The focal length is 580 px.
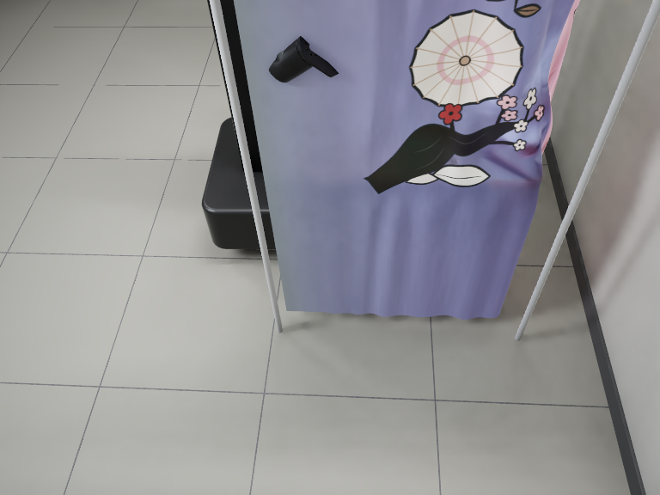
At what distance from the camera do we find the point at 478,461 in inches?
74.68

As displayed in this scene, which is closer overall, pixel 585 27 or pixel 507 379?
pixel 507 379

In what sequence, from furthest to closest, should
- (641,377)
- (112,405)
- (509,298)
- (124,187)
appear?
(124,187) → (509,298) → (112,405) → (641,377)

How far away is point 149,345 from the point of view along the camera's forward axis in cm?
221.3

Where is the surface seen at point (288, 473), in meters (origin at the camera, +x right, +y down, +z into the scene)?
(-0.135, 0.731, 1.895)

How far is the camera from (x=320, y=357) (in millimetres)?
2153

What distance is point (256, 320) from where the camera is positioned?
7.434 ft

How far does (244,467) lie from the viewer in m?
1.912

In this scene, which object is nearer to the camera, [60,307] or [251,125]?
[251,125]

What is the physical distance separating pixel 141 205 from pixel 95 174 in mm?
345

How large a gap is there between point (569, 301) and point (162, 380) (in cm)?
156.5

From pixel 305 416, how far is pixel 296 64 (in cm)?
119.8

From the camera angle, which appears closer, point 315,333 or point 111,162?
point 315,333

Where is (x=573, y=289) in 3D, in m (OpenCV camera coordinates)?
(0.959, 0.164, 2.302)

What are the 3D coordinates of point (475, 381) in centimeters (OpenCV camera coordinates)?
(51.6, 47.6, 207.1)

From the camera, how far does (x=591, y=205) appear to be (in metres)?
2.220

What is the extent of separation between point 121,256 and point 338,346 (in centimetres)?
102.4

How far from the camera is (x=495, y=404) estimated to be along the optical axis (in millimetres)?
2016

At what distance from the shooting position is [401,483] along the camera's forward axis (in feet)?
6.107

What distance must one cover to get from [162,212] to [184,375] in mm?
838

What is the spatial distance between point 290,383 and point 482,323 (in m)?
0.756

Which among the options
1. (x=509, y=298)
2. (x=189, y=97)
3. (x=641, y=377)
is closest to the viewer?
(x=641, y=377)

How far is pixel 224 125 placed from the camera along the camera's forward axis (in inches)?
99.05
